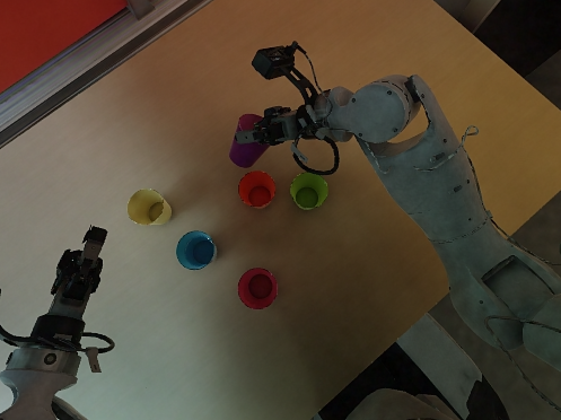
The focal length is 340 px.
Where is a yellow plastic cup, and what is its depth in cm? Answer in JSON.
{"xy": [152, 210], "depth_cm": 75.2}
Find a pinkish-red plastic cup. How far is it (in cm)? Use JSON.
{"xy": [257, 287], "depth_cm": 70.5}
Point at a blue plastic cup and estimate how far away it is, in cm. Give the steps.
Location: (192, 253)
Edges: (181, 264), (209, 236)
Apparent size = √((209 − 181)² + (264 − 236)²) = 40 px
Physical size ≈ 7.7 cm
Distance = focal length × physical size ÷ apparent size = 340 × 7.7 ÷ 40 = 65.5 cm
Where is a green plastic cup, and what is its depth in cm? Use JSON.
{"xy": [314, 185], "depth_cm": 73.1}
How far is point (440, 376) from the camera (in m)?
0.98
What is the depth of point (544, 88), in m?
1.55
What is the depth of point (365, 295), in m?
0.70
